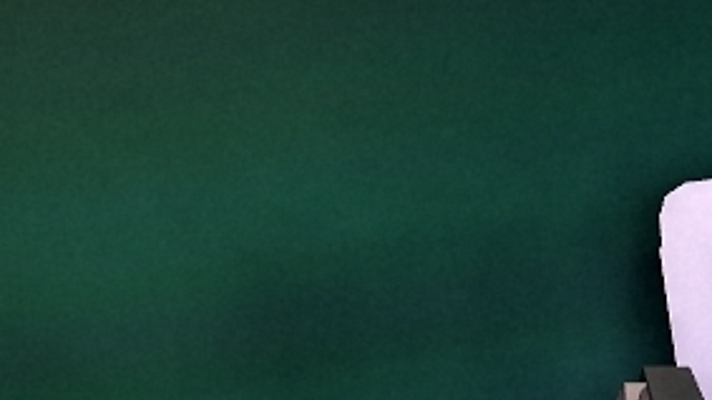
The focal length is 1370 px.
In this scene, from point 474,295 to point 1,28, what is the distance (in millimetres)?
106

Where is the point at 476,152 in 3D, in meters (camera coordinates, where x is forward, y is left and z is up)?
(0.279, -0.024, 0.009)

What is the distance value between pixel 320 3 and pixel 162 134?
0.041m

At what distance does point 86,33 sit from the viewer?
0.258 m

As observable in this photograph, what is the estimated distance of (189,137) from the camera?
0.262 m

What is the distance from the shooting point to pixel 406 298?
0.892 feet

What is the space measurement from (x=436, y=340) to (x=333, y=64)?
0.058 m

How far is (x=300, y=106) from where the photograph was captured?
10.60 inches

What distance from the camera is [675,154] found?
29.2 centimetres

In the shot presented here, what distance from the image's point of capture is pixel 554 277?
0.282m

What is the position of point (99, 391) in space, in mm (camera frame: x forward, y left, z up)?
(252, 48, -36)

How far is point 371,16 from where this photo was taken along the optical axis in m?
0.275

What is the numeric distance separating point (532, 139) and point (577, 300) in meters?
0.034

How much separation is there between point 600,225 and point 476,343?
0.036 m

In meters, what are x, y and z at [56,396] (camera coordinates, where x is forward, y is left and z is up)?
(0.250, 0.056, -0.036)

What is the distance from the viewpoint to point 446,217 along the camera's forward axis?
27.6 centimetres

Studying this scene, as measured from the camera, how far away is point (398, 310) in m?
0.271

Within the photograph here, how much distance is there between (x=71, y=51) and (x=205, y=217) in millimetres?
40
